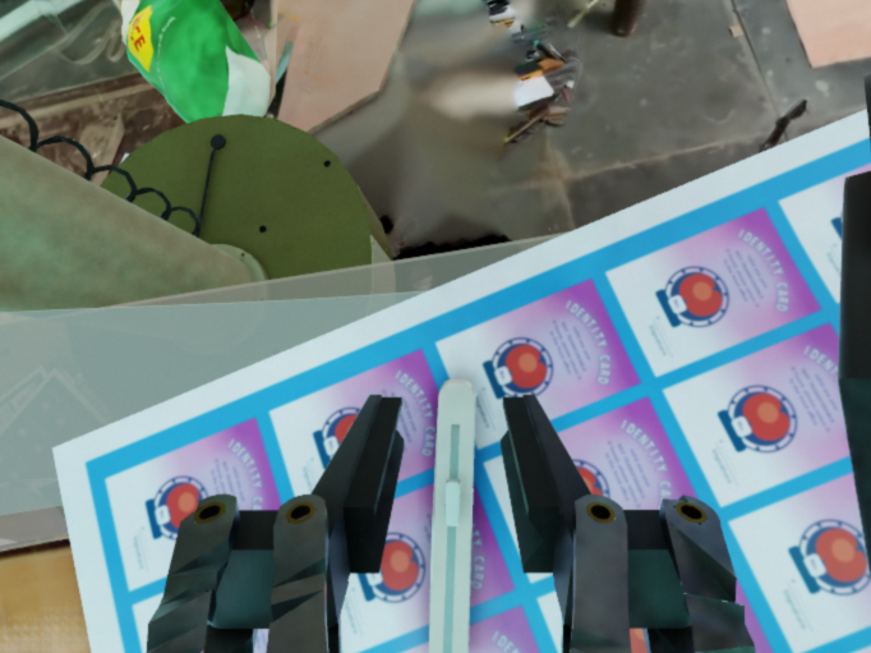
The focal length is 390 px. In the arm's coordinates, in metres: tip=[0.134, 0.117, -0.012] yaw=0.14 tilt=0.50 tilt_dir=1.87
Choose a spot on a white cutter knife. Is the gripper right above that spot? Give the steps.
White cutter knife: at (450, 458)
Where the gripper would land: (456, 417)
Gap right in the picture ≈ -0.002 m
Gap up in the picture ≈ -0.016 m
Picture right, in the arm's axes = (cos(yaw), sin(yaw)) = (cos(0.14), sin(0.14)) = (0.990, 0.140)
Picture up, in the arm's axes = (-sin(yaw), cos(yaw)) = (-0.140, 0.990)
Move = gap right · picture right + gap up · picture up = -0.002 · (0.990, 0.140) + (-0.016) · (-0.140, 0.990) = (0.000, -0.016) m
Target = tip + move = (0.134, 0.117) + (0.000, -0.016) = (0.134, 0.101) m
Distance to move = √(0.000² + (-0.016)²) = 0.016 m
Lined up (within 0.02 m)? 0.016 < 0.02, so yes
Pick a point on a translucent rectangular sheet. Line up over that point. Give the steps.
Translucent rectangular sheet: at (160, 355)
Where the gripper would land: (456, 417)
Gap right in the picture ≈ -0.150 m
Gap up in the picture ≈ 0.028 m
Picture right, in the arm's axes = (cos(yaw), sin(yaw)) = (cos(0.14), sin(0.14)) = (0.990, 0.140)
Picture up, in the arm's axes = (-sin(yaw), cos(yaw)) = (-0.140, 0.990)
Move = gap right · picture right + gap up · picture up = -0.150 · (0.990, 0.140) + 0.028 · (-0.140, 0.990) = (-0.152, 0.007) m
Target = tip + move = (0.134, 0.117) + (-0.152, 0.007) = (-0.018, 0.124) m
Distance to move = √((-0.152)² + 0.007²) = 0.152 m
Lined up before moving (within 0.02 m)? 0.152 ≥ 0.02, so no
